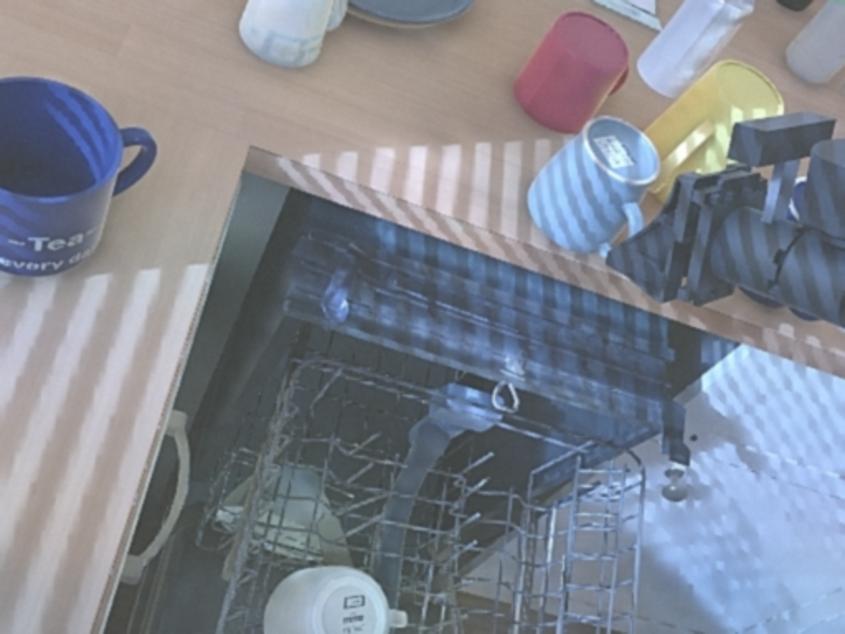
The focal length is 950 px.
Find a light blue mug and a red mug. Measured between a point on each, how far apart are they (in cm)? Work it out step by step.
Light blue mug: at (578, 203), depth ≈ 79.8 cm
Red mug: at (590, 73), depth ≈ 85.9 cm
Offset in the image plane ≈ 12.7 cm
Depth offset = 85.9 − 79.8 = 6.1 cm
Total distance = √(offset in the image plane² + depth offset²) = √(12.7² + 6.1²) = 14.1 cm
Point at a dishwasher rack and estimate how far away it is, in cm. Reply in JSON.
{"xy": [443, 415], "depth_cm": 96.2}
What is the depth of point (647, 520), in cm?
125.7
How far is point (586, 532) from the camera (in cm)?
130.5
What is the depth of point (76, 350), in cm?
60.9
